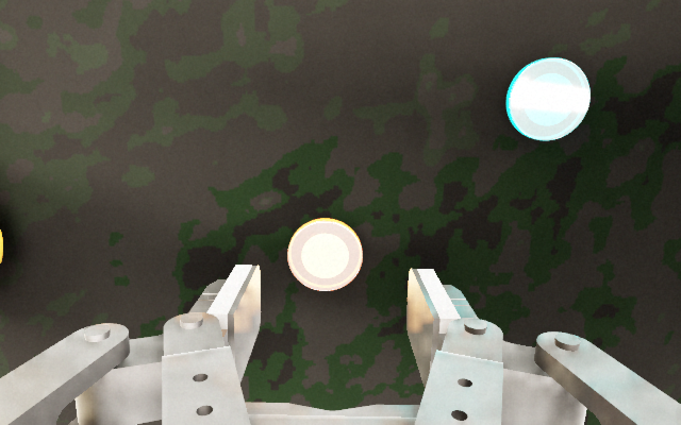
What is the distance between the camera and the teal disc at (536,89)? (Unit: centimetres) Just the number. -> 17.4
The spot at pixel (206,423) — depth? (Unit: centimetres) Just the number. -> 7.1
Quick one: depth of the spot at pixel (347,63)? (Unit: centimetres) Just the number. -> 17.8
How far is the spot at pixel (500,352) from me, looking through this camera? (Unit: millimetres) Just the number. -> 102
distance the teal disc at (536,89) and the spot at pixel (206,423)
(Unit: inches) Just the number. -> 6.1
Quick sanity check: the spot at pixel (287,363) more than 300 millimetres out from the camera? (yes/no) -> No
